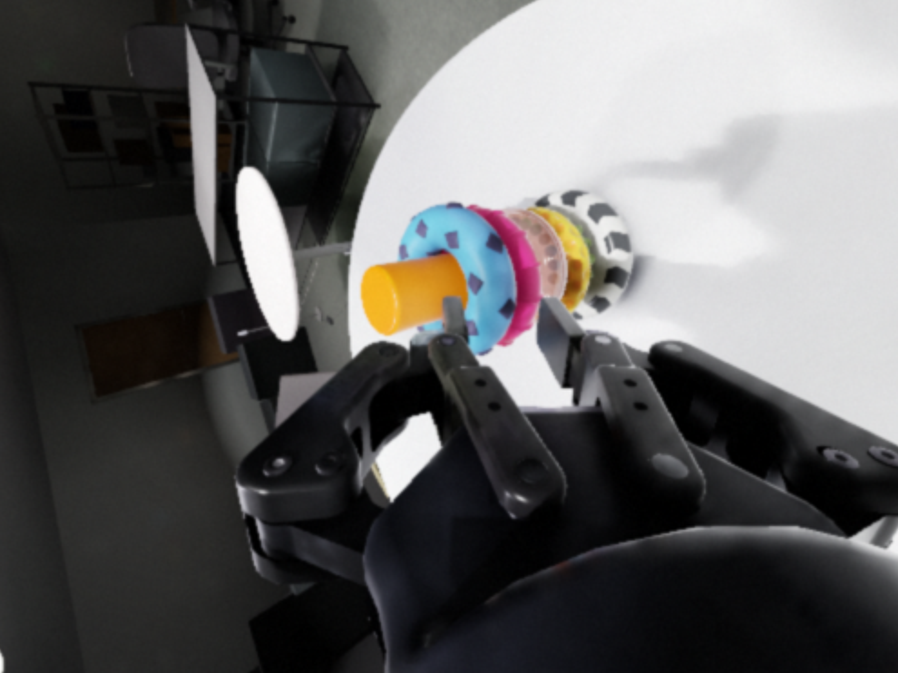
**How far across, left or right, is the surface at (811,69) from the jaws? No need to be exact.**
Right 7 inches

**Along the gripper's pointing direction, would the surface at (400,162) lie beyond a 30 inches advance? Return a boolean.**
False

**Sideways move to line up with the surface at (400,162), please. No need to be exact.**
Left 2 inches

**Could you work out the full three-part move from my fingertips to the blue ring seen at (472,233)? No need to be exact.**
Left 0 inches, up 1 inch and forward 2 inches

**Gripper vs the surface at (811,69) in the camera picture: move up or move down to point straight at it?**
Up

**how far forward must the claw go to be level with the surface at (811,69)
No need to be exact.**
3 inches

